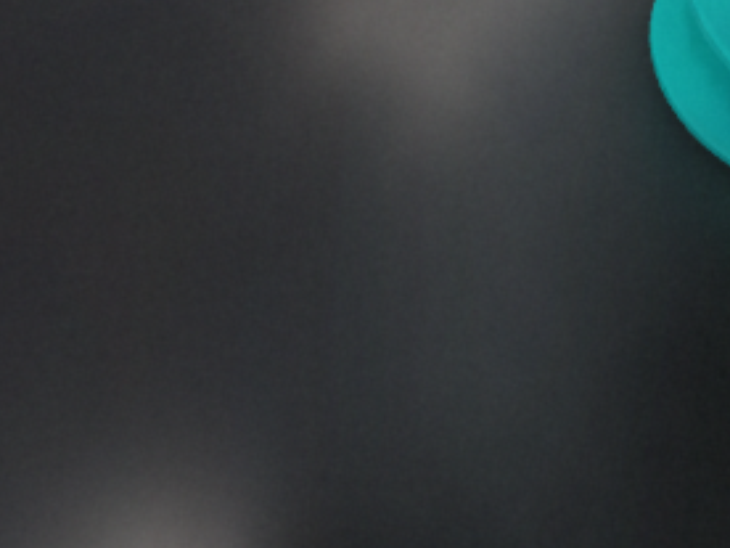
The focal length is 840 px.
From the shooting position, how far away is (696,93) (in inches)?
5.83

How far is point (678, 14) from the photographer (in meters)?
0.153

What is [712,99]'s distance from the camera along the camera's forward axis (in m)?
0.146

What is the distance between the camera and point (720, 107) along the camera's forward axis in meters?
0.145

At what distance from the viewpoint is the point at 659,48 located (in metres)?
0.154

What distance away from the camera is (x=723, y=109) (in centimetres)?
14.5
